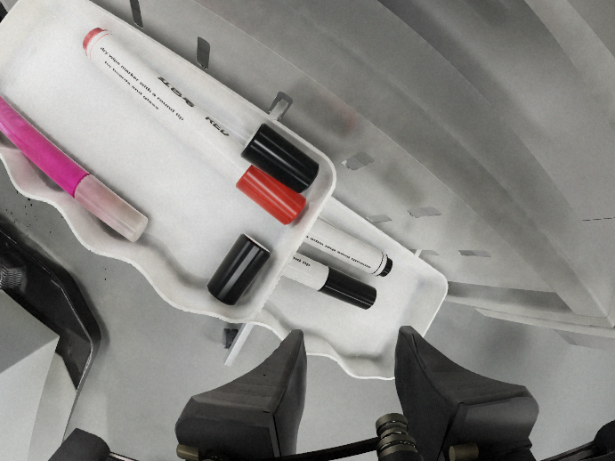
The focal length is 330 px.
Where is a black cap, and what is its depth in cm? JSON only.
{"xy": [259, 151], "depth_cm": 12.4}
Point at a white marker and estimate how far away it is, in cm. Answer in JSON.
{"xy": [170, 100], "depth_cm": 12.3}
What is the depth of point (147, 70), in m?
0.120
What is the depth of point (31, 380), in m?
0.366
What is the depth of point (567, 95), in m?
0.342
